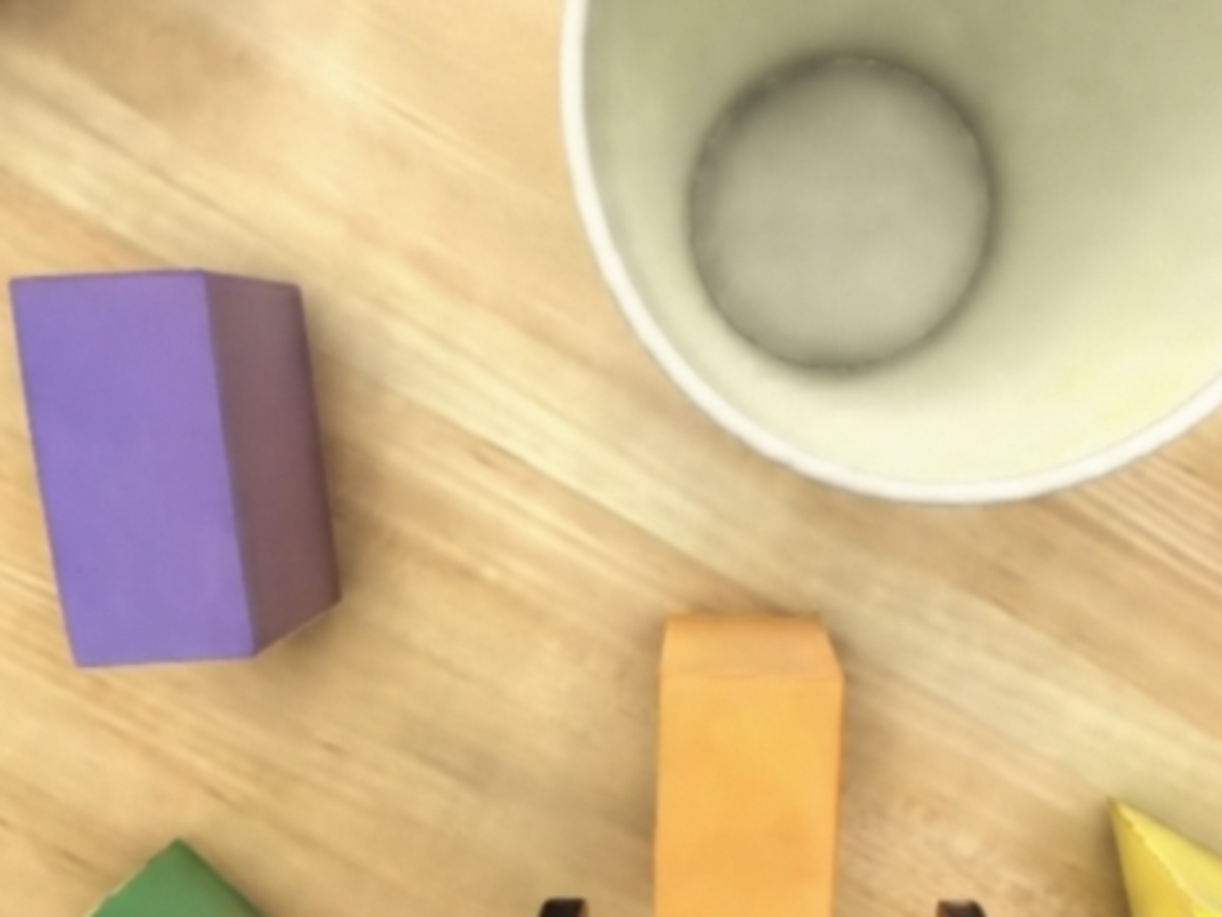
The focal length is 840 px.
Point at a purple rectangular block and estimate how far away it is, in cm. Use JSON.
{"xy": [132, 358], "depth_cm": 15.7}
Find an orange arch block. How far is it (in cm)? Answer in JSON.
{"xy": [760, 815], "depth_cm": 17.2}
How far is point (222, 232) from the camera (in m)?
0.19
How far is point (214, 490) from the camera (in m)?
0.16
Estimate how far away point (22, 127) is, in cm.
18.8
